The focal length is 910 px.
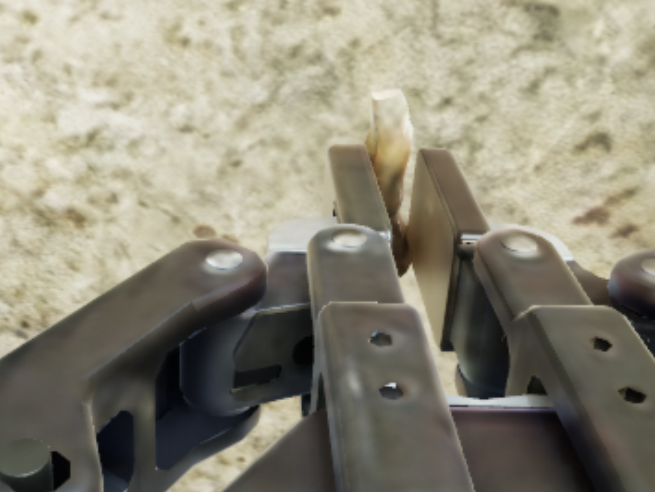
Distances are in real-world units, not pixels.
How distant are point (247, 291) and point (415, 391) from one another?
3.3 cm

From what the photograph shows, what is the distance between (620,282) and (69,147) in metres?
0.197

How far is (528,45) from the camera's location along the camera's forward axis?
0.248 metres

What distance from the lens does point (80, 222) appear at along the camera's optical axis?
0.300 m

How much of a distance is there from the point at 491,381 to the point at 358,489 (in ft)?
0.197

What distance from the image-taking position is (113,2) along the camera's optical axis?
0.247 metres

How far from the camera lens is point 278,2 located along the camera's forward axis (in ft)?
0.802

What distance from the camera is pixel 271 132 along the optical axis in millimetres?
272

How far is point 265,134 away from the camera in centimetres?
27.2

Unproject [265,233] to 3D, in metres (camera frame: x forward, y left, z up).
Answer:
(0.297, 0.020, 0.004)

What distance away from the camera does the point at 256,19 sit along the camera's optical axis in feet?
0.814

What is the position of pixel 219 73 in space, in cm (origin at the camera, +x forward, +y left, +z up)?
(26.0, 3.2, 5.0)

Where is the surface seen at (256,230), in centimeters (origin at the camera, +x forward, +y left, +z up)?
(29.6, 2.3, 0.5)

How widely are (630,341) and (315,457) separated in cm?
3.9

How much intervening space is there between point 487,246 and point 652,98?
0.480 feet

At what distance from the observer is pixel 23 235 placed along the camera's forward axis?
12.03 inches

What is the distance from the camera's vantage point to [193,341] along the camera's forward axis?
0.409ft

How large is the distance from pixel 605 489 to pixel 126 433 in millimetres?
55
